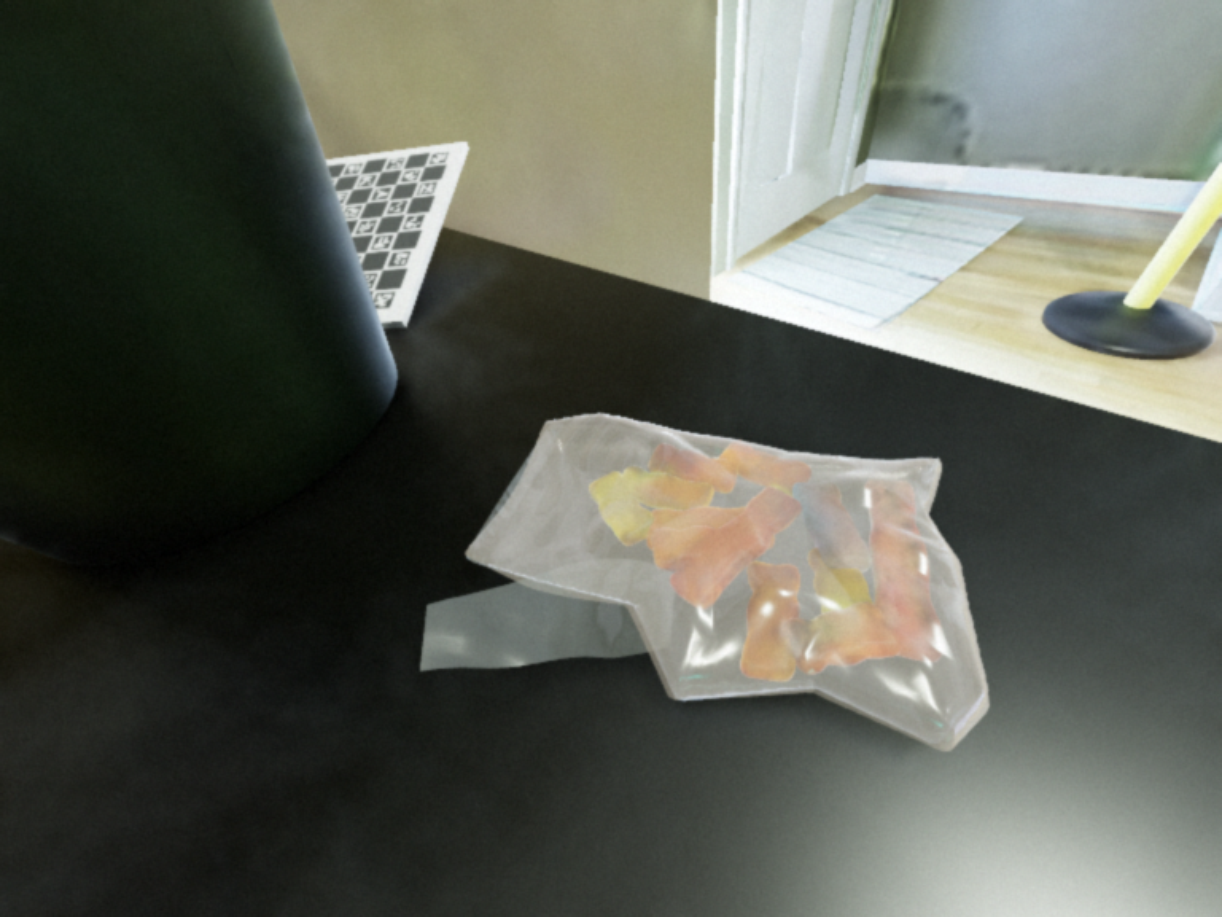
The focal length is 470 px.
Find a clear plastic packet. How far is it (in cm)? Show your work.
Pixel: (788, 534)
Endpoints: (477, 534), (968, 609)
Apparent size = sqrt((968 - 477)^2 + (609 - 534)^2) = 497 px
Real size: about 13.7 cm
Distance from the camera = focal length * real size / apparent size = 470 * 13.7 / 497 = 13.0 cm
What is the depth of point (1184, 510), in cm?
14.1
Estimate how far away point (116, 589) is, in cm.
17.8
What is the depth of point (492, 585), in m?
0.156
